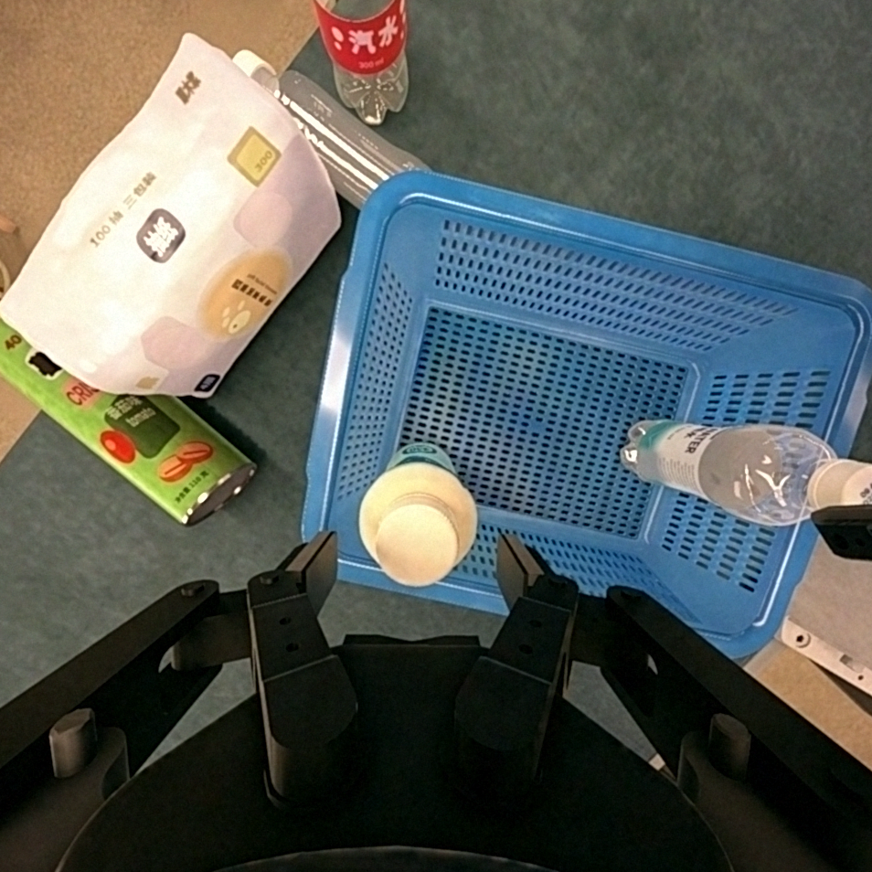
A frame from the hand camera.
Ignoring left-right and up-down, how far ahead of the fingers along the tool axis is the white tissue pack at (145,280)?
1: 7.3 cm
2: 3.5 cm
1
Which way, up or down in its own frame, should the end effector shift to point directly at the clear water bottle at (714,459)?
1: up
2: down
1
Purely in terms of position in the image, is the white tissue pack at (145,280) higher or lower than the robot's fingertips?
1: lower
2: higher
2
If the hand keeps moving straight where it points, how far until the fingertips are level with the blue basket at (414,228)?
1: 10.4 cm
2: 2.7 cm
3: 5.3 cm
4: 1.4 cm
1
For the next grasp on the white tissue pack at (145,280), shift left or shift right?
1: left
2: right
1
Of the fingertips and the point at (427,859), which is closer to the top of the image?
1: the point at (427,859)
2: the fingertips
2
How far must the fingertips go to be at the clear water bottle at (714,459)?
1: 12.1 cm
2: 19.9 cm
2
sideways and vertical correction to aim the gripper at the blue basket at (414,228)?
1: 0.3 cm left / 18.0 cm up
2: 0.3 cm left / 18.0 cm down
1
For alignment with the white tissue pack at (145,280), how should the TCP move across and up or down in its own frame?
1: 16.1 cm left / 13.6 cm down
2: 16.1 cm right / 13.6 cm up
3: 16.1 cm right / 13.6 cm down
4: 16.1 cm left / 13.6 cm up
4
